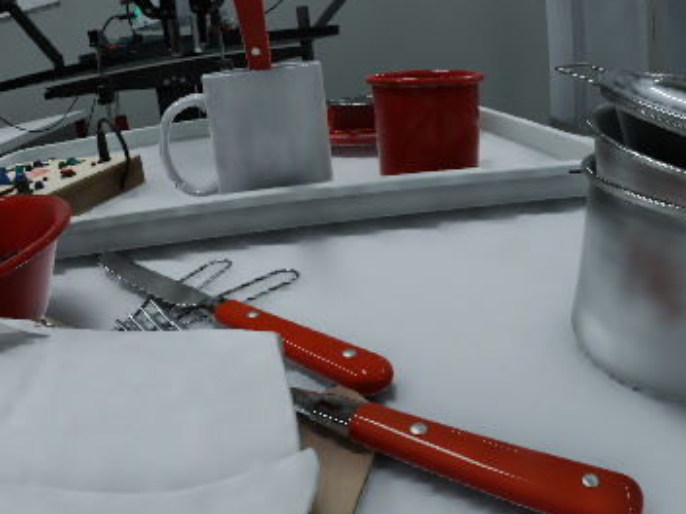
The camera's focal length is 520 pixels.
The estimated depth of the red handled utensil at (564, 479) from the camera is 4.5 in.
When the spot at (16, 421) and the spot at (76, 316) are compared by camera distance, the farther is the spot at (76, 316).
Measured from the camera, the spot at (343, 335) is 8.3 in away.
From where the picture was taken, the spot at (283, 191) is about 11.9 in away.
